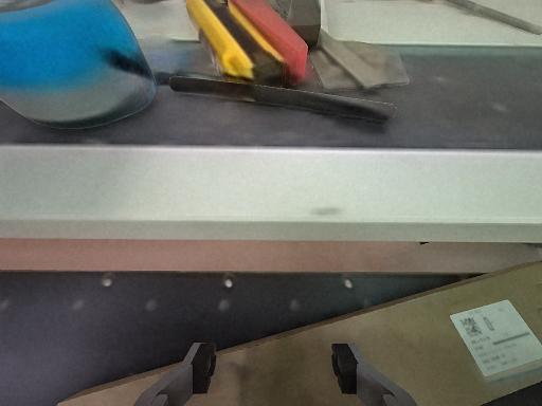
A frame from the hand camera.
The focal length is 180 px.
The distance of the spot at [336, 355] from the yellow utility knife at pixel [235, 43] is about 0.206 m.
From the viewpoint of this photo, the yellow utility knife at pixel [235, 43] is 0.109 m away.
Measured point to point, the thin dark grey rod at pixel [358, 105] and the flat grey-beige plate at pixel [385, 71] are 0.057 m apart.
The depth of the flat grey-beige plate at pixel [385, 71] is 0.121 m.
